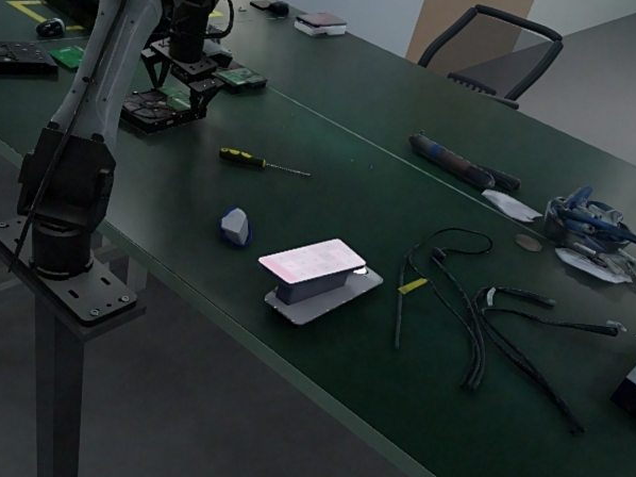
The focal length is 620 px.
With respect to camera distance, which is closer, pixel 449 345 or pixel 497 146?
pixel 449 345

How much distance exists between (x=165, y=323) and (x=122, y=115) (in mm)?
838

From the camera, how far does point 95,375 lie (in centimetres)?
154.6

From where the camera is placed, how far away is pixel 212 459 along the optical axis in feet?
4.710

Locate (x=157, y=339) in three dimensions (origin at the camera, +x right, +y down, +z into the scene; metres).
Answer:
(-0.441, 0.278, 1.700)

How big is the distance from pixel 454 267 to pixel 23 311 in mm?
1236

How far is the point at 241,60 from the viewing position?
1468mm

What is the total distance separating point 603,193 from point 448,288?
0.629 meters

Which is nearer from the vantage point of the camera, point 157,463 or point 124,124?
point 124,124

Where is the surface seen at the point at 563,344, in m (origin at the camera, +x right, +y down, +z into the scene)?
(0.336, 0.146, 0.862)

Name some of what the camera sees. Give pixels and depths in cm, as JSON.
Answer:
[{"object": "hard drive", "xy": [145, 116], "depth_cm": 104.6}]

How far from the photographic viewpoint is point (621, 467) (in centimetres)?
69.9

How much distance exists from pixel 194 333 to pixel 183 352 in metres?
0.082

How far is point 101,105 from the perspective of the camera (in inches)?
26.03

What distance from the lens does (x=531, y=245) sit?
106.7 centimetres

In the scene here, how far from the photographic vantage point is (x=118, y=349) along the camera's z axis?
5.358 ft

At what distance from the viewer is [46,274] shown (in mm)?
671

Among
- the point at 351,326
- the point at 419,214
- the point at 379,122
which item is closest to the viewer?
the point at 351,326
